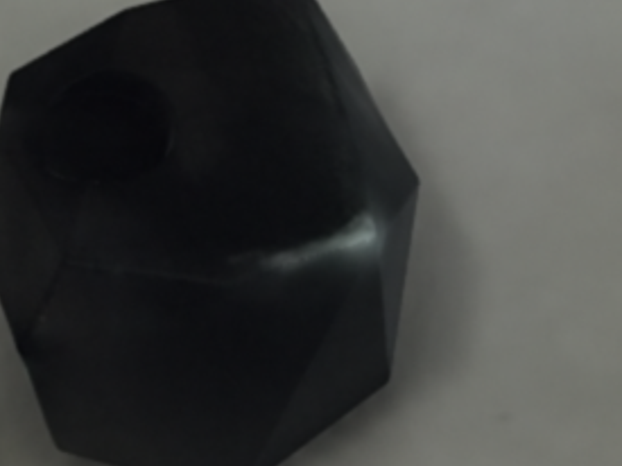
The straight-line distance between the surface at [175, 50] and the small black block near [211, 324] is 0.04 m.
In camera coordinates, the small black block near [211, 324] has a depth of 0.67 m.
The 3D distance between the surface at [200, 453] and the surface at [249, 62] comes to 0.06 m.
